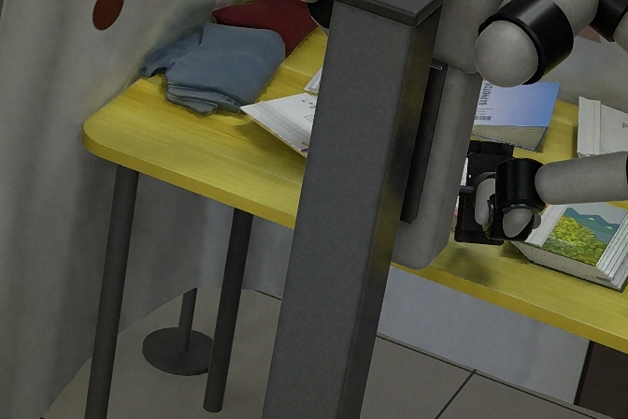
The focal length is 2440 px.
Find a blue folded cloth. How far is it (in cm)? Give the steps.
Pixel: (231, 53)
Edges: (142, 62), (271, 77)
Apparent span = √((271 − 142)² + (77 − 62)²) = 130 px
Physical span ≈ 19.4 cm
Distance from the camera = focal length × physical span / apparent span = 2440 × 19.4 / 130 = 364.1 cm
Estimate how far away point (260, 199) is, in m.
3.344
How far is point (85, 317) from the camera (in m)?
3.818
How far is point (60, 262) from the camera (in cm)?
358.4
